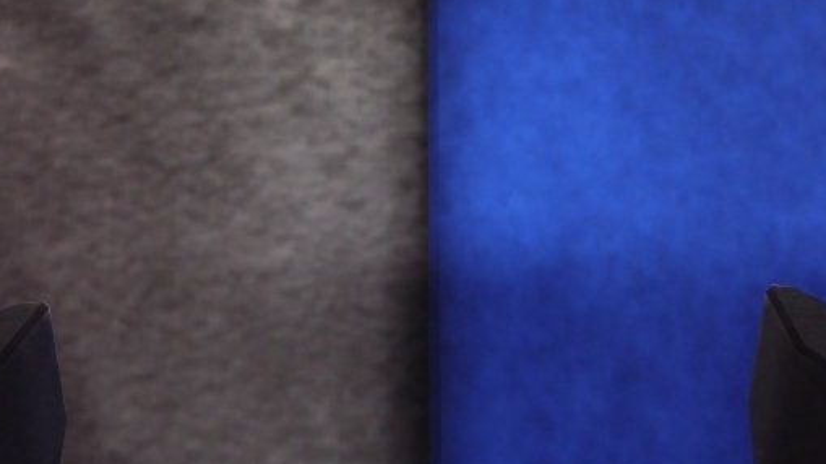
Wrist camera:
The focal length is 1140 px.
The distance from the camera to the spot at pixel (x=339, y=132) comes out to 13 cm.
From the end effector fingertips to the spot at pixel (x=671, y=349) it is 4 cm.
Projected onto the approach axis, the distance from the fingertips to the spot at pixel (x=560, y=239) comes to 3 cm.
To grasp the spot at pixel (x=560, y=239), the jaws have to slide right.
